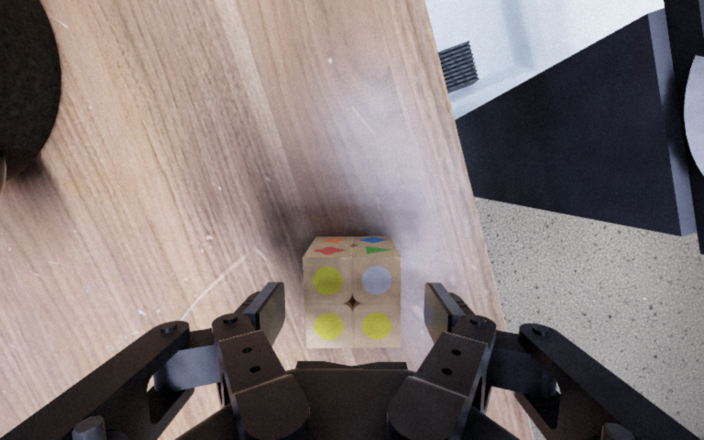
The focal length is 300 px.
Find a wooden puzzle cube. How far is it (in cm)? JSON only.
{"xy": [353, 279], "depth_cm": 14.9}
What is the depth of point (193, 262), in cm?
20.0
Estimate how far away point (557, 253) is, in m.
1.07
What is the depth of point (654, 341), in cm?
111.1
